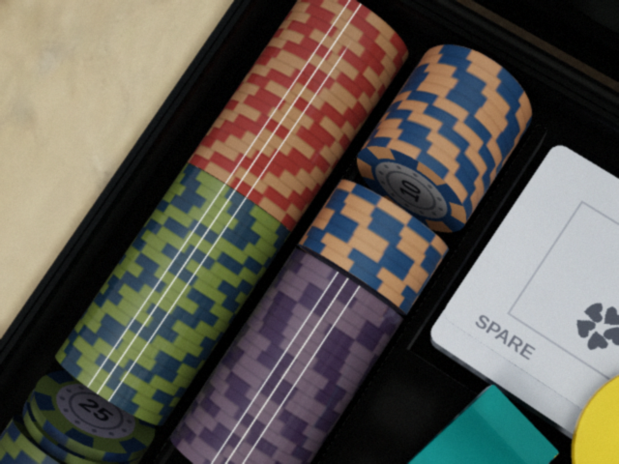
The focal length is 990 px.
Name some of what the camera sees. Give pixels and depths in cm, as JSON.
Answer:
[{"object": "green poker chip", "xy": [38, 430], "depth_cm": 28.3}]

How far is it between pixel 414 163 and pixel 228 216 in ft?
0.183

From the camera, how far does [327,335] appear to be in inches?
10.90

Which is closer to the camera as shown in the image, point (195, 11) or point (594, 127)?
point (594, 127)

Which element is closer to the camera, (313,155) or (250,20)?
(313,155)

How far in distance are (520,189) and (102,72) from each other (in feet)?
0.492

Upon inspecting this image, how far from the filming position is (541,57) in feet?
0.944

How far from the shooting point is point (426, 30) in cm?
31.0

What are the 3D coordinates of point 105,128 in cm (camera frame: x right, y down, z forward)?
(-7.1, -3.6, 34.2)

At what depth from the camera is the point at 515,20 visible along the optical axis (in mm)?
288

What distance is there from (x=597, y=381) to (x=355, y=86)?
11.1 cm

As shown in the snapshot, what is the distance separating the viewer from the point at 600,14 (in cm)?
28.7

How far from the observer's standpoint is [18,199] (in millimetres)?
341

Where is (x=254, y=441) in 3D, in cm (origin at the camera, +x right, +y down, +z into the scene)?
(-1.5, 5.8, 27.4)

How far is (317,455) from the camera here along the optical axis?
0.309 meters

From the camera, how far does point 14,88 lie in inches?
13.71

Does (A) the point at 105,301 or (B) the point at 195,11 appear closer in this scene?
(A) the point at 105,301

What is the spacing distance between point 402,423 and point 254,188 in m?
0.082
